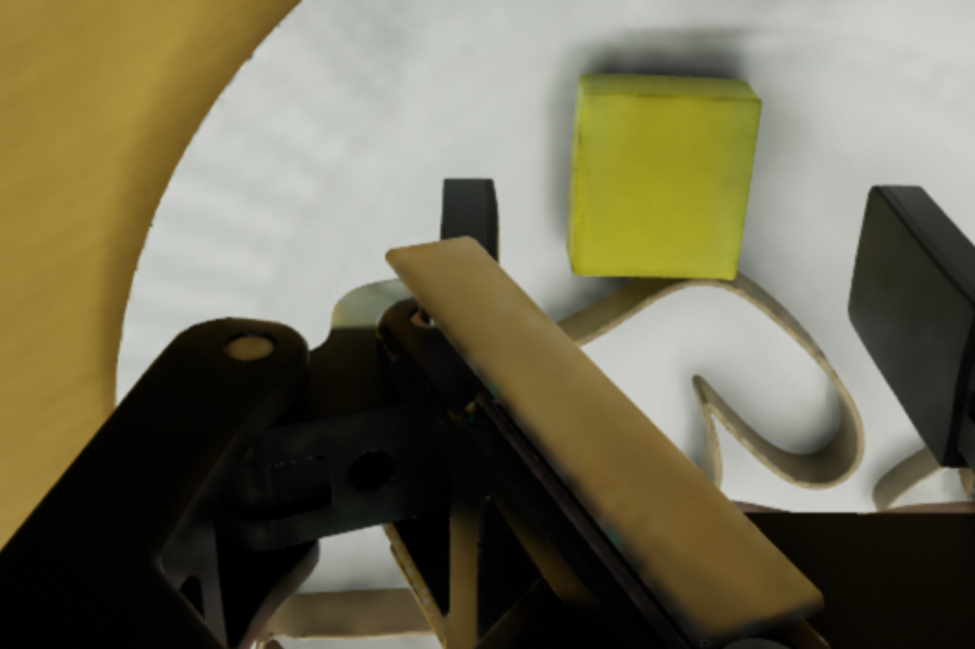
What gripper opening do I need for the yellow block at (631,141), in mm? Leave out the unit.
Answer:
30
depth from camera for the yellow block at (631,141)
(in mm) Leave out the unit.
Answer:
195
If you measured straight from the wide rubber band at (631,297) to the yellow block at (631,141) with a ruler, what would you get, in mm? Leave out the unit.
Answer:
31
